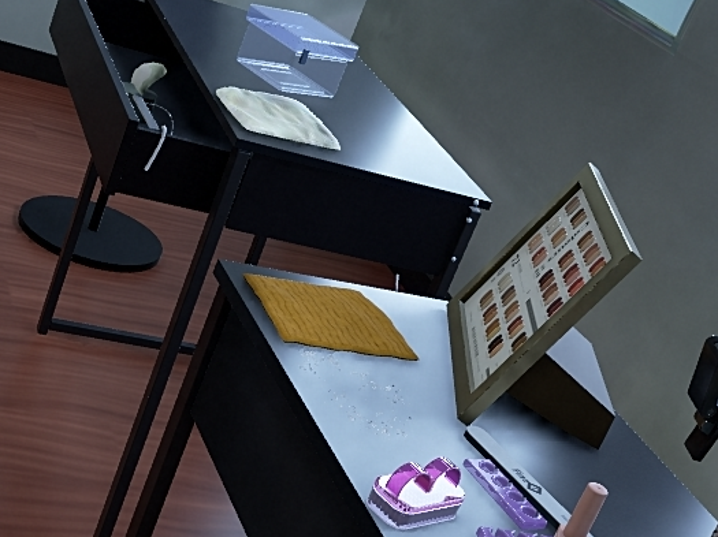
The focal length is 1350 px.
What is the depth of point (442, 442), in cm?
120.4
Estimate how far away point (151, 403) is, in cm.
192.4
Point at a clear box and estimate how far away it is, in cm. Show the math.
Location: (286, 59)
Edges: (243, 40), (347, 64)
Size in pixels = sqrt((347 - 243)^2 + (64 - 40)^2) = 107 px
Actual size ≈ 16.7 cm
Depth = focal length * actual size / size in pixels = 1350 * 16.7 / 107 = 210.7 cm
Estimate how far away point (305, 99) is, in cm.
208.6
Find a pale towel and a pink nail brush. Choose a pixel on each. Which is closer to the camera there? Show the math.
Pale towel: pixel (287, 115), depth ≈ 192.1 cm
Pink nail brush: pixel (424, 487), depth ≈ 106.1 cm
Compare the depths: 106.1 < 192.1
Closer to the camera: pink nail brush
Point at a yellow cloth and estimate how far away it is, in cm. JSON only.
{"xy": [301, 321], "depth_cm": 130.3}
